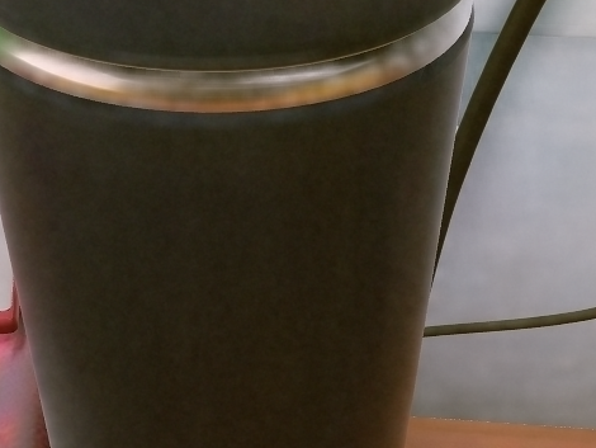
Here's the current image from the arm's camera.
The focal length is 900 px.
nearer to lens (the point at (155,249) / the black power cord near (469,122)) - The point at (155,249)
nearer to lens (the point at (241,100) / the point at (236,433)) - The point at (241,100)
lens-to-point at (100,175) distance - 9.8 cm
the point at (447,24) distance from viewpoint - 10.3 cm
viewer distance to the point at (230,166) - 9.5 cm
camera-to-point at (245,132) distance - 9.3 cm
